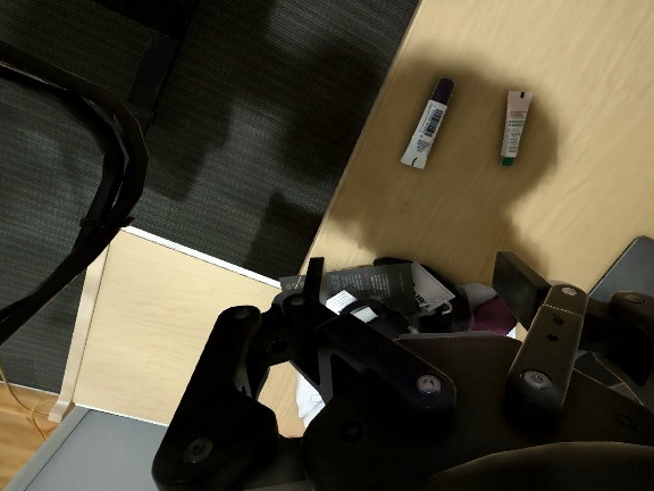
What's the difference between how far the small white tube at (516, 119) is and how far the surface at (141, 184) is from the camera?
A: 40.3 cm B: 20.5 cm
B: 20.5 cm
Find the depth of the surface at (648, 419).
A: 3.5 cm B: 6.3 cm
B: 6.3 cm
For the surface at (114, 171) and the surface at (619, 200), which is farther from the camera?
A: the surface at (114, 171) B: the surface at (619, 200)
B: the surface at (619, 200)
